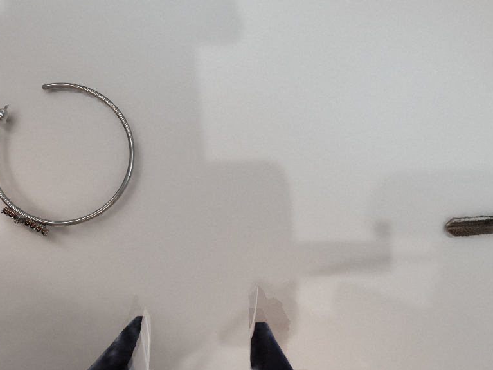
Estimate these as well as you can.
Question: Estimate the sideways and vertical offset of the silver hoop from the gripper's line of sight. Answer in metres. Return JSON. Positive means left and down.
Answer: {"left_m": 0.066, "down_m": -0.003}

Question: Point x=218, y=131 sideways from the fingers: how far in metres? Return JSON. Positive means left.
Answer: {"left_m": -0.003}

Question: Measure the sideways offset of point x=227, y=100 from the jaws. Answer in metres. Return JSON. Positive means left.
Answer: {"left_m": -0.007}

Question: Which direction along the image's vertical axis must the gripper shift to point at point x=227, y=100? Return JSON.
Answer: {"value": "up"}

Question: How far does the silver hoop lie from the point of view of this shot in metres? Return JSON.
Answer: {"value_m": 0.149}

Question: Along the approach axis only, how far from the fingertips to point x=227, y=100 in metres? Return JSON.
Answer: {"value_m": 0.082}

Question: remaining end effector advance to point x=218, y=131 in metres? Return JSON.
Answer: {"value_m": 0.076}

